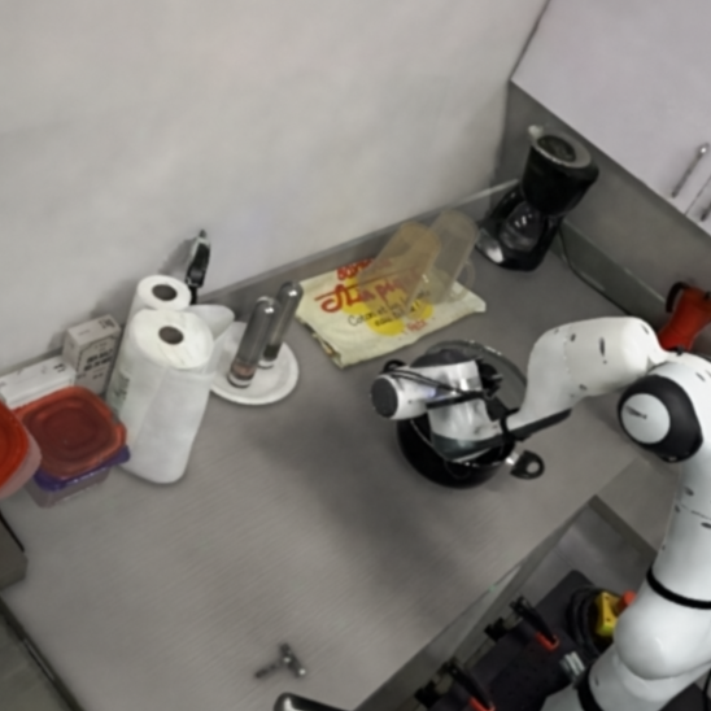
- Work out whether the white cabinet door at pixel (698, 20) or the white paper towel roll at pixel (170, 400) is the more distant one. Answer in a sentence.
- It's the white cabinet door.
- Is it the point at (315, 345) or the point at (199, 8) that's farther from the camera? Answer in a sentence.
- That would be the point at (315, 345).
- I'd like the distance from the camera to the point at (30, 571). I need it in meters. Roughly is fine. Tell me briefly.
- 1.5 m, roughly.
